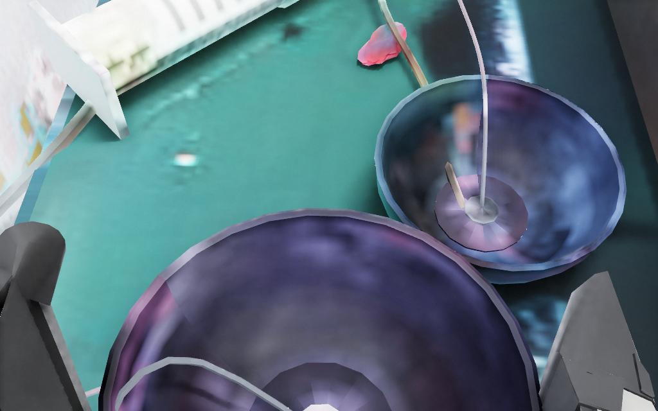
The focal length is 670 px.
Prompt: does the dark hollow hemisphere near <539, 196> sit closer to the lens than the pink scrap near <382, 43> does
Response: yes

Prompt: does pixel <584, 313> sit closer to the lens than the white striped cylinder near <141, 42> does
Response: yes

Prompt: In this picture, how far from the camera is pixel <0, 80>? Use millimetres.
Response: 269 millimetres

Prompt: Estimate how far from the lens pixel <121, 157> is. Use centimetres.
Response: 25.1 centimetres

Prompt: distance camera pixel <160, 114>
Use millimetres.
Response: 263 millimetres

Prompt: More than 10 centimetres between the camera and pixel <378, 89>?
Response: yes

